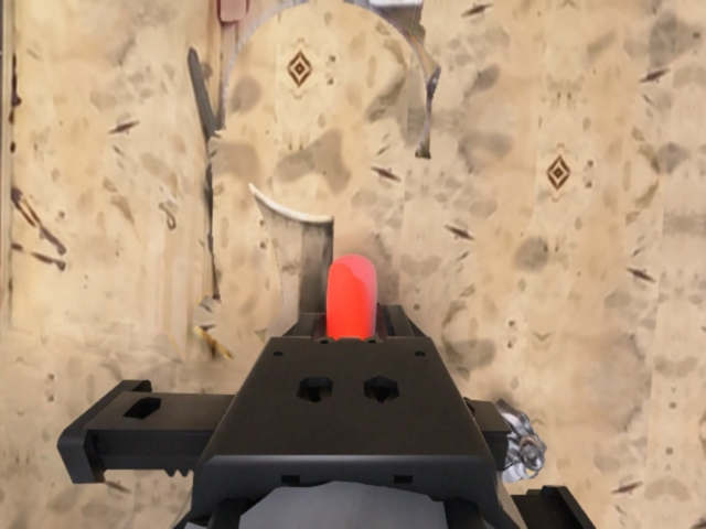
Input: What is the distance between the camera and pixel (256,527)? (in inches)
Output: 1.1 inches
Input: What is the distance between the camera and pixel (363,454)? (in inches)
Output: 1.2 inches
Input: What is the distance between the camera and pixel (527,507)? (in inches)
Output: 2.4 inches
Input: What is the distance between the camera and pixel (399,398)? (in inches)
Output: 1.5 inches
